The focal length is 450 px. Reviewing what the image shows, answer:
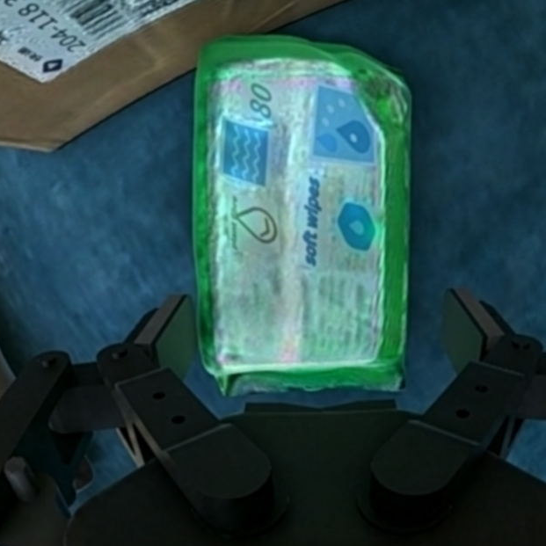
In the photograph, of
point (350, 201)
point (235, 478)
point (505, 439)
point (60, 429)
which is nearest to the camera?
point (235, 478)

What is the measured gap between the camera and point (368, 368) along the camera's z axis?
170mm

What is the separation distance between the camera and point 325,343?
0.491 feet

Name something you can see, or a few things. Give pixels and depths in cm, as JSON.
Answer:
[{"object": "green wet wipes packet", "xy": [270, 123], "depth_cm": 13.6}]

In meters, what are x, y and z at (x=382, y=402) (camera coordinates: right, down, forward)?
(0.022, 0.027, 0.088)

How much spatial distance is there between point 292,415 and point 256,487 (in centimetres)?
2.9

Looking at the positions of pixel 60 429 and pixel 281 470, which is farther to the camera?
pixel 60 429

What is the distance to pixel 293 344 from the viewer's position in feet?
0.492

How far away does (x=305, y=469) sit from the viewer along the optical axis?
70 millimetres

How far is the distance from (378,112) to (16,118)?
12.6 centimetres

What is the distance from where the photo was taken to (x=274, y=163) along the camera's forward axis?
139mm

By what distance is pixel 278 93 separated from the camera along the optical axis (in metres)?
0.134

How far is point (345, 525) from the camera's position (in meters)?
0.058

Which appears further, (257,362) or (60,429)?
(257,362)

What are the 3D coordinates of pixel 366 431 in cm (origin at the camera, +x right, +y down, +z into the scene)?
(1.7, 3.0, 7.8)

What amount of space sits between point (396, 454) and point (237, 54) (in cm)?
13.0

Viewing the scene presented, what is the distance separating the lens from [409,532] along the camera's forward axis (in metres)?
0.054

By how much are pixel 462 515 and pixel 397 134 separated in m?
0.119
